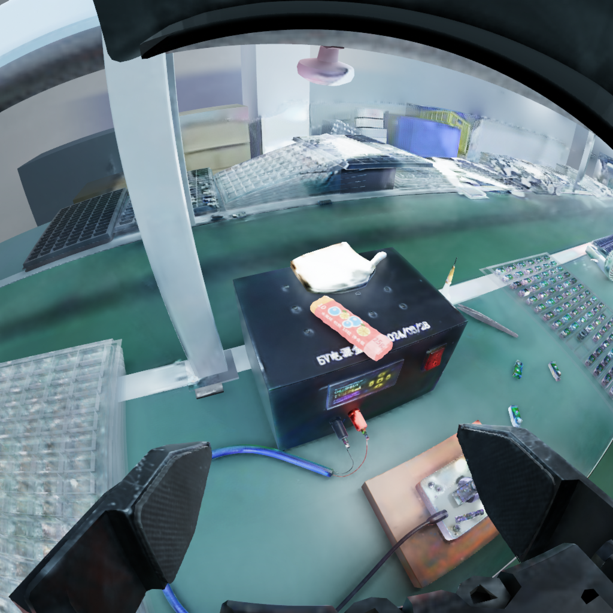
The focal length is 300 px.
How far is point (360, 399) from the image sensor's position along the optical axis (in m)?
0.277

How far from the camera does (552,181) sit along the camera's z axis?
105.3cm

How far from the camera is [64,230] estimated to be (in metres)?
0.669

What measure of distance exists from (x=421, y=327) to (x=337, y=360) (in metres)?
0.088

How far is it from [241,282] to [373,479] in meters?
0.236

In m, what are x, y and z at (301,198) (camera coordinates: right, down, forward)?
(-0.014, -0.289, 0.778)

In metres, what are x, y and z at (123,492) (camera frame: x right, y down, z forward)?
(-0.037, 0.038, 0.046)

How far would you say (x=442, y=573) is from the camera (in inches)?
6.83

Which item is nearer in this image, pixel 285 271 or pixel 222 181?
pixel 285 271

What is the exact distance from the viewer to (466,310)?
44.3cm

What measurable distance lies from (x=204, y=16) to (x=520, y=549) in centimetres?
10.3

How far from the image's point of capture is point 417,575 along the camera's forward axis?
0.578 ft

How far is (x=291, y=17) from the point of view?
1.2 cm

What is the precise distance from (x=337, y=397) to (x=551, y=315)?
0.471 meters

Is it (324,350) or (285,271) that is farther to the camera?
(285,271)

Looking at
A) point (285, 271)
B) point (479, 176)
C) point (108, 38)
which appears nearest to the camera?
point (108, 38)

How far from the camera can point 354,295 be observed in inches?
11.60

